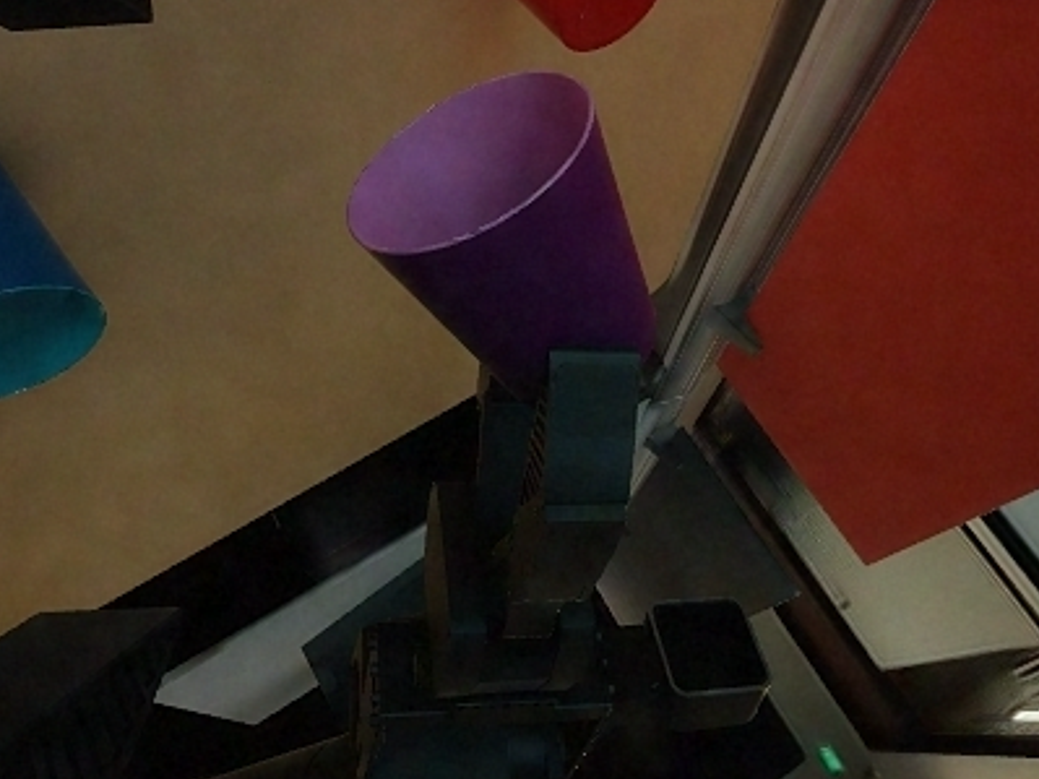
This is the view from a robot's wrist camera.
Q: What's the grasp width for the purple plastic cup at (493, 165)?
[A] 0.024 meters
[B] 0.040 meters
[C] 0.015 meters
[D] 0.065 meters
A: [D] 0.065 meters
